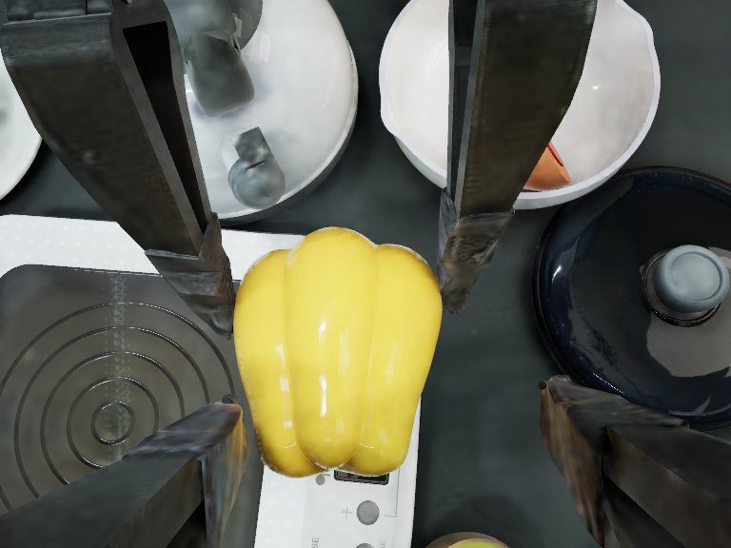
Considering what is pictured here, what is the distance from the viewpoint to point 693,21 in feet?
1.145

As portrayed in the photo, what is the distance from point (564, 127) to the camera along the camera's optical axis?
330 millimetres

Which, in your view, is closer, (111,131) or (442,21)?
(111,131)

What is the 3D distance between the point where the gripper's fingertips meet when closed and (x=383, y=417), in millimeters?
4

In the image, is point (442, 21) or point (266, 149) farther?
point (442, 21)

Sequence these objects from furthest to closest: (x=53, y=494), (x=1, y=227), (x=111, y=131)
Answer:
(x=1, y=227)
(x=111, y=131)
(x=53, y=494)

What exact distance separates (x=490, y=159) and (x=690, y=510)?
0.077 m

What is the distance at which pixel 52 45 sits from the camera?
4.94 inches

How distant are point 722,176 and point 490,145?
0.741ft

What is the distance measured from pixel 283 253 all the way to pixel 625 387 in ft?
0.568

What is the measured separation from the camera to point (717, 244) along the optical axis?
0.984 ft

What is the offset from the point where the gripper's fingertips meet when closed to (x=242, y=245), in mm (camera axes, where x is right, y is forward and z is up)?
(-54, 134, 38)

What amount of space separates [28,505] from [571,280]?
9.48 inches

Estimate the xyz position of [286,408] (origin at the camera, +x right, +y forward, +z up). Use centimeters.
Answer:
(-1.6, 15.1, -2.8)

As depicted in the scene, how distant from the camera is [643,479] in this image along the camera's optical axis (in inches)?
4.25

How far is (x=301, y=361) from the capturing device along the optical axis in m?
0.153

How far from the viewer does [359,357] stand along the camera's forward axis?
153 mm

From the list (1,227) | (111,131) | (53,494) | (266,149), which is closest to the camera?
(53,494)

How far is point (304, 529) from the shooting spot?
25.3 cm

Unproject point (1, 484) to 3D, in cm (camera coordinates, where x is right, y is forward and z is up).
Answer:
(-13.0, 25.9, -7.5)

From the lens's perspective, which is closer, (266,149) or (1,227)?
(266,149)

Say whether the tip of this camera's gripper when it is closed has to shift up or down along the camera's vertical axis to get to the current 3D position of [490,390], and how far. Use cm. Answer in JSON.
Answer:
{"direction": "down", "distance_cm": 2.1}

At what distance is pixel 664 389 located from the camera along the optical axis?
284mm

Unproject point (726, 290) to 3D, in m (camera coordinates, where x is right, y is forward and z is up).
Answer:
(0.138, 0.279, -0.006)

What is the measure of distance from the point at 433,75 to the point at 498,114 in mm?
210

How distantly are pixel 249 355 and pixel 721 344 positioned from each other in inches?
8.23

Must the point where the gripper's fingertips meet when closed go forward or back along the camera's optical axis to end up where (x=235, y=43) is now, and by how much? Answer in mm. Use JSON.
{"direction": "forward", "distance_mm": 83}
